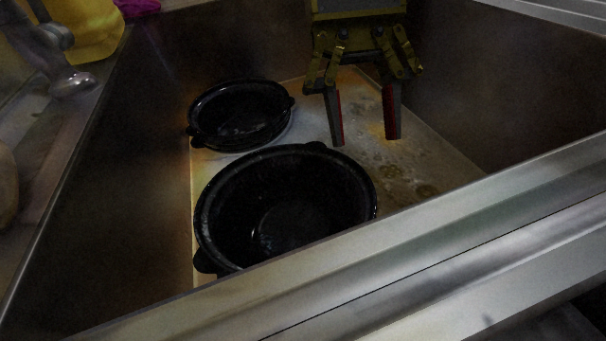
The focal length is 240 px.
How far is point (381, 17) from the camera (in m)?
0.23
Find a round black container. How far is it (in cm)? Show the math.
Pixel: (314, 214)
Edges: (262, 211), (334, 221)
Apparent span = √((334 - 262)² + (221 - 211)²) = 73 px
Physical span ≈ 10.1 cm
Distance = focal length · physical span / apparent span = 240 · 10.1 / 73 = 33.2 cm
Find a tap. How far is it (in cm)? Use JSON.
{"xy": [13, 16], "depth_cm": 19.3}
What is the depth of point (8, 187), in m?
0.13
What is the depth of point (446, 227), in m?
0.10
